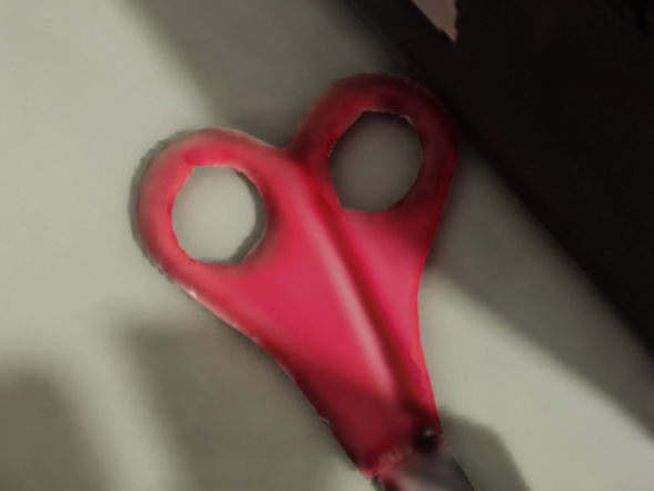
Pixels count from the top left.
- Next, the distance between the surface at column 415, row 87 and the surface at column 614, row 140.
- 4.8 centimetres.
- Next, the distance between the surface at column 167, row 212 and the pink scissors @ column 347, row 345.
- 3.9 centimetres.
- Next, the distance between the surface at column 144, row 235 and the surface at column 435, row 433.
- 5.9 centimetres.
